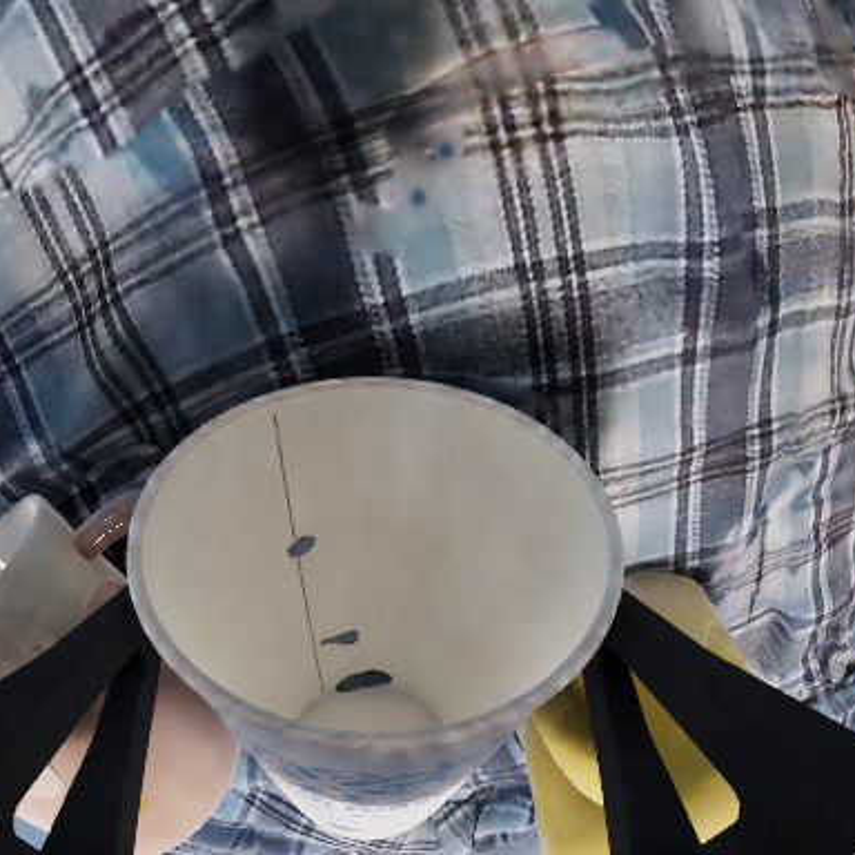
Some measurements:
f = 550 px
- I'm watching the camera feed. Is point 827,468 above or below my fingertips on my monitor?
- Above.
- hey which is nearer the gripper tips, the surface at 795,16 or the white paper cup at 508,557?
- The white paper cup.
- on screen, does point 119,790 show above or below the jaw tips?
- Below.
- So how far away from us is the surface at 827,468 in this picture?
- 14.4 cm.
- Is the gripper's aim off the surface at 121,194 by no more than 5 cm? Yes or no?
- No.
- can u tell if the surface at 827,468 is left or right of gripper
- Right.
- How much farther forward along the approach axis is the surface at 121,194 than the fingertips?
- 4.5 cm.
